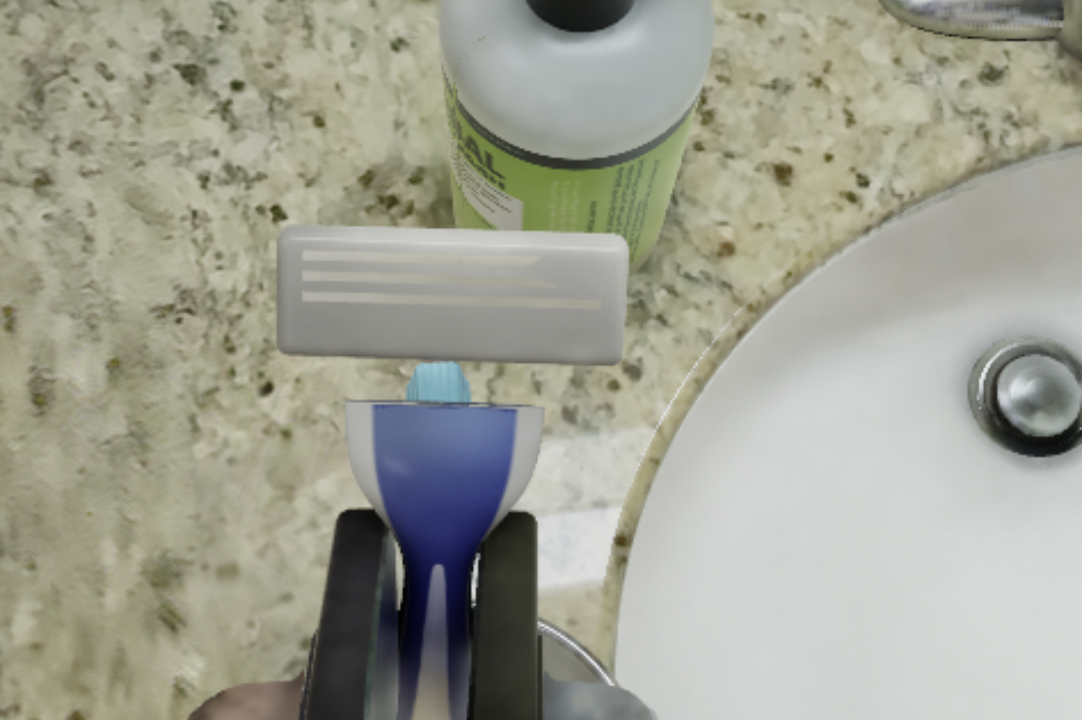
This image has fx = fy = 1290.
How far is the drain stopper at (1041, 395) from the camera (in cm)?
53.8
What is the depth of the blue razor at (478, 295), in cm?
14.0
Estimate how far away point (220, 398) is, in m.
0.39
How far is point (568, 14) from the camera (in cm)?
28.6
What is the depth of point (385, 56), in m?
0.44
